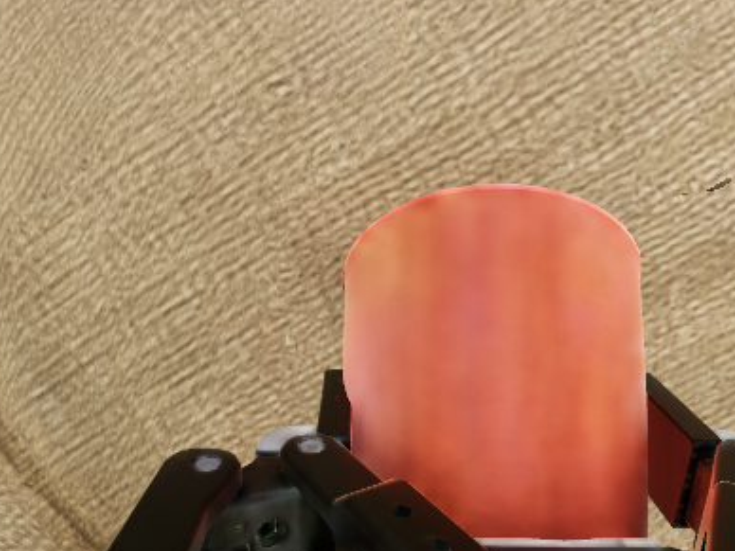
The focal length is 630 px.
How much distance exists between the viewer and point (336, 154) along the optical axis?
0.228 m

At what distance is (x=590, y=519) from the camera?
10.7 cm

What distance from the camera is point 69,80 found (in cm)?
23.2

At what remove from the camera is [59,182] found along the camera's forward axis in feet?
0.783

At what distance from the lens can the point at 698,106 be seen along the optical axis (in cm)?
21.9

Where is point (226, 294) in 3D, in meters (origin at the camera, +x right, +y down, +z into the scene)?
(-0.053, 0.008, 0.236)

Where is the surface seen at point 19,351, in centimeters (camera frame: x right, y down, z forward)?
(-13.7, 3.1, 24.6)

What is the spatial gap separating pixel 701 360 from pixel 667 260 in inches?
1.63

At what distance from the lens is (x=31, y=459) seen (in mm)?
255

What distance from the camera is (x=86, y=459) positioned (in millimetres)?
246

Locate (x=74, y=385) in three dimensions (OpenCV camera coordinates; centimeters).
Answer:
(-11.5, 4.4, 24.3)

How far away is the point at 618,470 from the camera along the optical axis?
114 mm

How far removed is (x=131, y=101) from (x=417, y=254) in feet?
0.467

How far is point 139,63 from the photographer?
228 millimetres
